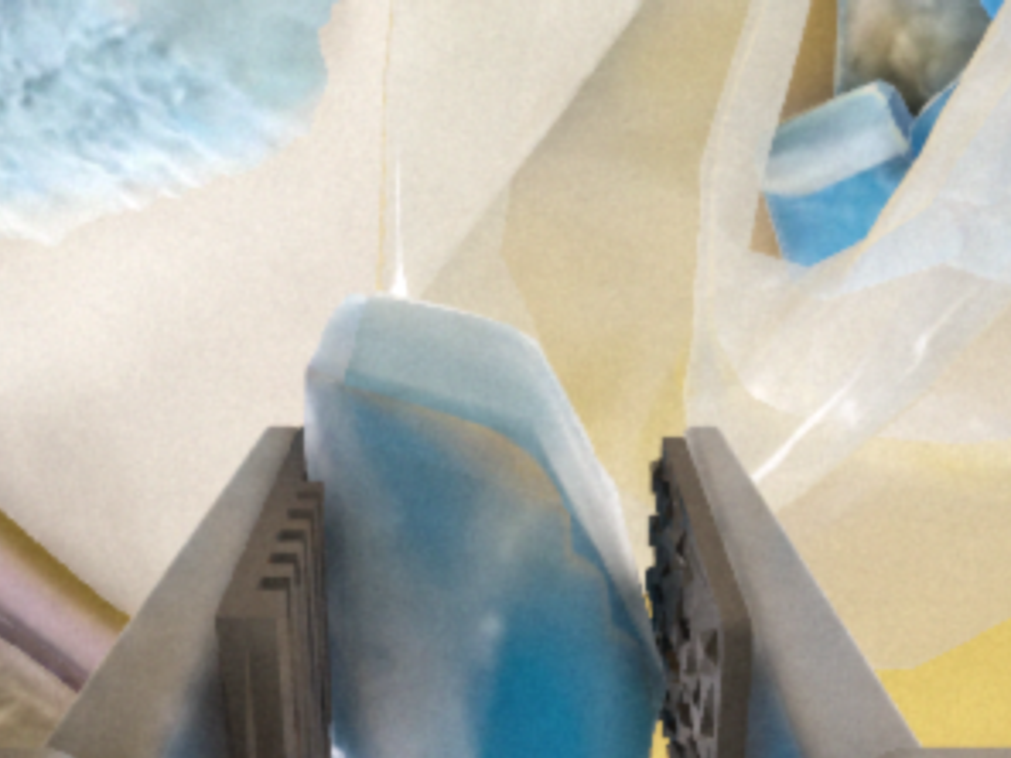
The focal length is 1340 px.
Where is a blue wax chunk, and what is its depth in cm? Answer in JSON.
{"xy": [428, 455], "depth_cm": 10.5}
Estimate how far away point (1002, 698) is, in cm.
33.2
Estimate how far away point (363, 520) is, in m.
0.107
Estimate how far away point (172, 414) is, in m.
0.383
